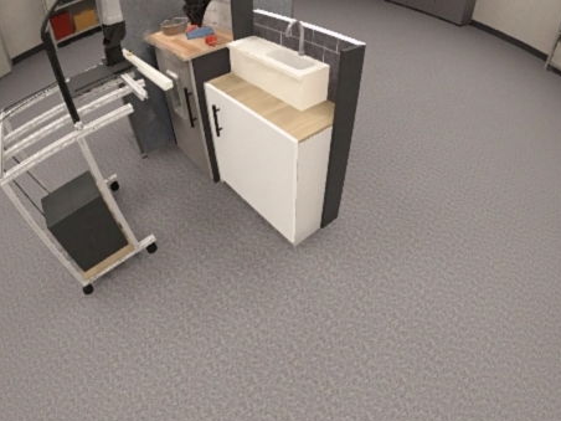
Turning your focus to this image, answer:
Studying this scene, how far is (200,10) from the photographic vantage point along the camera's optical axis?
1.011 metres

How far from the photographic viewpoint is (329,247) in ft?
3.857

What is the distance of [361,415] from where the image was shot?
78.4 cm

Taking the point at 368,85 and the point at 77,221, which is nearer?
the point at 77,221

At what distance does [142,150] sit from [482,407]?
5.887ft

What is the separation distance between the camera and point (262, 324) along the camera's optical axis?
987mm

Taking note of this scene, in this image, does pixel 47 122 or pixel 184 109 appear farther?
pixel 47 122

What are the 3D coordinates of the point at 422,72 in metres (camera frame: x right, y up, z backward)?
(1.109, 1.079, -2.193)

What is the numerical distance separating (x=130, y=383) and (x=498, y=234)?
1528 millimetres

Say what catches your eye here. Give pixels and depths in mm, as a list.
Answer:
- cupboard door (241, 147): 1070 mm
- grey appliance door (196, 140): 1277 mm

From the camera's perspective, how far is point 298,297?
3.440ft

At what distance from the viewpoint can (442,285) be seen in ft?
3.445

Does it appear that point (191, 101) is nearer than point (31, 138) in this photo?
No

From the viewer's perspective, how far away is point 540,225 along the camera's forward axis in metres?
1.200

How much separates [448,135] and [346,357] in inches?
54.07

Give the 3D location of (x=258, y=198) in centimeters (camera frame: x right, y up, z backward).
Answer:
(-8.0, 4.5, -117.7)

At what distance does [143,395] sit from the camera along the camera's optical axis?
2.690 ft

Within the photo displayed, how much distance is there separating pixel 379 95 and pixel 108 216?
67.65 inches
